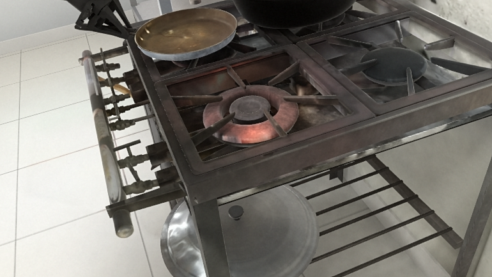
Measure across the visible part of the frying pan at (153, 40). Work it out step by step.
Actual size ≈ 22.2 cm
Edge pixels: (136, 44), (237, 24)
Size in pixels = sqrt((237 - 136)^2 + (44 - 24)^2) = 103 px
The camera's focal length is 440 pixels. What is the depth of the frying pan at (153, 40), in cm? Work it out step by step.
Distance from the camera = focal length * actual size / size in pixels = 440 * 22.2 / 103 = 94.8 cm
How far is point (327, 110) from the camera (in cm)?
92.2
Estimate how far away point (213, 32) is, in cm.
97.6
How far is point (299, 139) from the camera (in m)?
0.685
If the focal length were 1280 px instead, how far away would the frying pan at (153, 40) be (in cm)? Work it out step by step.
Distance from the camera = focal length * actual size / size in pixels = 1280 * 22.2 / 103 = 275.9 cm
